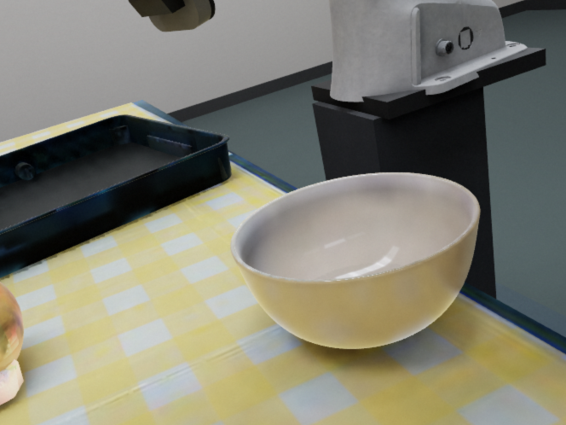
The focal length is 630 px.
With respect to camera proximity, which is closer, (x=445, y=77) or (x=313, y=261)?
(x=313, y=261)

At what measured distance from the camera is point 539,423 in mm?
238

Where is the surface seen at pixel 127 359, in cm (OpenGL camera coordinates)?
(-8.5, -8.0, -33.3)

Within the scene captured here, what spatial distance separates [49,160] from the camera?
739 mm

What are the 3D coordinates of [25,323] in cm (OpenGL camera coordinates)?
(-16.8, -7.2, -39.6)

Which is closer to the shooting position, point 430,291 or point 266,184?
point 430,291

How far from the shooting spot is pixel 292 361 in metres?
0.304

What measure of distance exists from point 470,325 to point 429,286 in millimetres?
57

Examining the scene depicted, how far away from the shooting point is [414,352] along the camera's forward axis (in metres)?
0.292

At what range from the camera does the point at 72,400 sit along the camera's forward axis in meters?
0.308

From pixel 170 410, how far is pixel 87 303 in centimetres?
14.6

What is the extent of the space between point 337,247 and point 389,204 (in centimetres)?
3.8

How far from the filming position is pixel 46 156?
73.6 cm

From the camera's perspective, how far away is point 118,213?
51.8 centimetres

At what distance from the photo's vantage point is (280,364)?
0.994ft

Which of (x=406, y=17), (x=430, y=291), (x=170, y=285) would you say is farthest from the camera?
(x=406, y=17)

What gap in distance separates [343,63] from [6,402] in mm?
509
